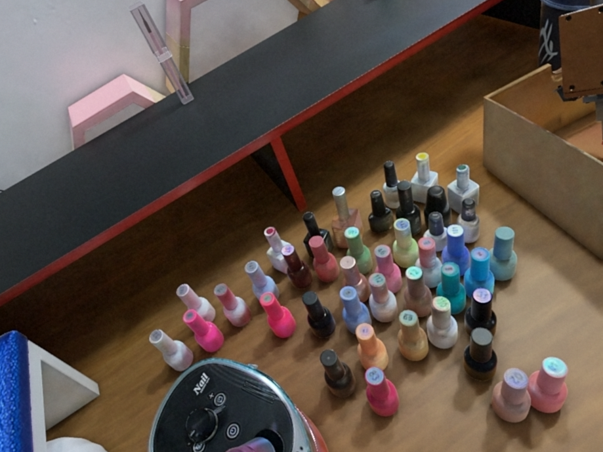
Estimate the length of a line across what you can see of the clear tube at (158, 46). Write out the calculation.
Physical size ≈ 16.3 cm
Edges: (134, 3), (189, 101)
Size in the image = √((189 - 134)² + (101 - 3)²) = 112 px
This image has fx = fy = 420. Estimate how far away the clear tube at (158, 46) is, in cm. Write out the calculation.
Depth = focal length · physical size / size in the image = 420 · 16.3 / 112 = 61.1 cm
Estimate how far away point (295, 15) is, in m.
0.884
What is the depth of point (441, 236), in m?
0.537
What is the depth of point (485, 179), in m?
0.608
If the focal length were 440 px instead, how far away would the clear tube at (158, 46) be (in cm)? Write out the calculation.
Depth = focal length · physical size / size in the image = 440 · 16.3 / 112 = 64.0 cm
